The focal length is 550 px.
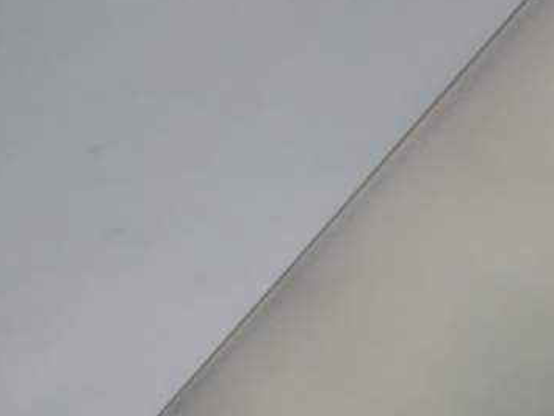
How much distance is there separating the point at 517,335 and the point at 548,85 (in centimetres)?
10.1

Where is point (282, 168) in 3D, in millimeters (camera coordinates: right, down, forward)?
(3, -14, 213)

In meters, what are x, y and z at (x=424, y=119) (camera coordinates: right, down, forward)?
(0.067, -0.038, 0.243)

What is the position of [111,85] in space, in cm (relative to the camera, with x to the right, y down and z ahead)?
(-4.1, -3.1, 15.3)

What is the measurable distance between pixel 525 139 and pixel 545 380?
0.095 m

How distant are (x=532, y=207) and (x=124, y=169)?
0.489 feet

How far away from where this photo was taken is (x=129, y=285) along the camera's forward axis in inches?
8.15

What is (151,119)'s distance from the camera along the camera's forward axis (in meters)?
0.167

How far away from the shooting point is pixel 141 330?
0.229 meters

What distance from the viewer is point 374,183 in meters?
0.248

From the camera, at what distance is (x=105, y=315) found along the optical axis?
0.210 meters

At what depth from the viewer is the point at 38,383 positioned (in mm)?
214

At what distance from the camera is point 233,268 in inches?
9.35

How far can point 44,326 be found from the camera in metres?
0.196

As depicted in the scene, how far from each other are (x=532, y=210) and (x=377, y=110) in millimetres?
73

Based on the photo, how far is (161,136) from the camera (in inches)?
6.80
